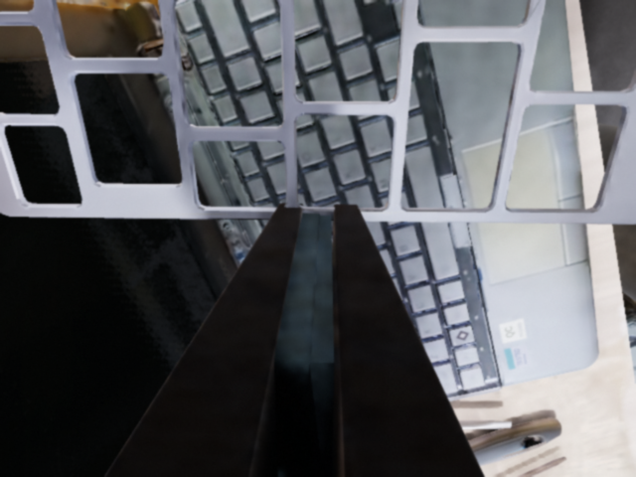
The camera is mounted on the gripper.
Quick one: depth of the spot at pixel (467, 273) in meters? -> 0.217 m
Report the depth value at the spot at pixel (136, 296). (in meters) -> 0.159 m
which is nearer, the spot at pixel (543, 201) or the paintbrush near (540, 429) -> the spot at pixel (543, 201)
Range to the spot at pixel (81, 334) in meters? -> 0.136 m
